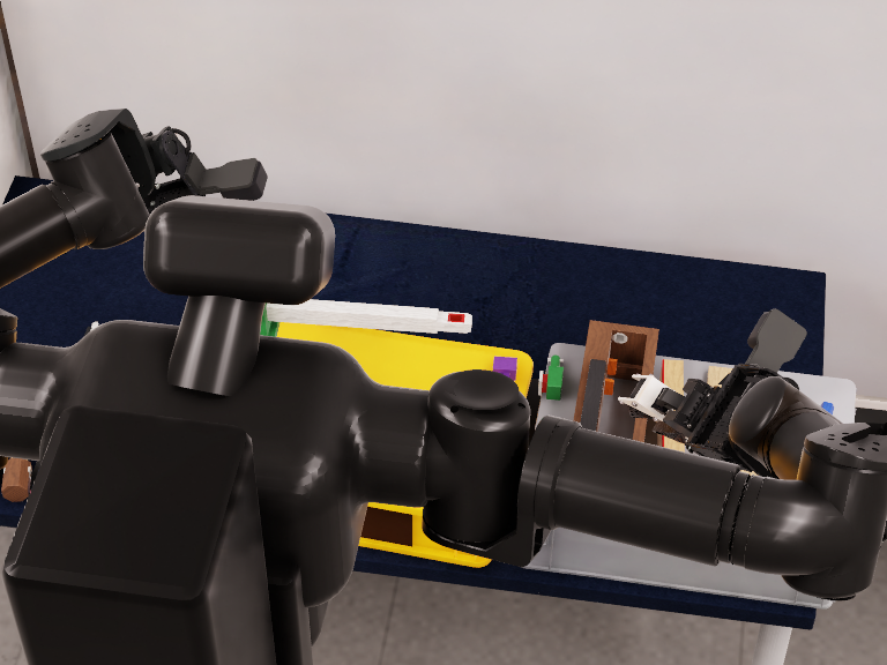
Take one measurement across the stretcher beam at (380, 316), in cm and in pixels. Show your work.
Physical size ≈ 24.5 cm
Edge pixels: (267, 308), (472, 323)
Apparent size = √((472 - 267)² + (323 - 308)²) = 206 px
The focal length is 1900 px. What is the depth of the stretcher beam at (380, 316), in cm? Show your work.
Distance = focal length · physical size / apparent size = 1900 · 24.5 / 206 = 226.0 cm
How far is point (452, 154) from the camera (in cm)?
274.3
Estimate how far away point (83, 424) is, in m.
1.412
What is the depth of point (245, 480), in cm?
140.5
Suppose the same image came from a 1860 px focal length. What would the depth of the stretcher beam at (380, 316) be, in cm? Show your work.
Distance = focal length · physical size / apparent size = 1860 · 24.5 / 206 = 221.2 cm
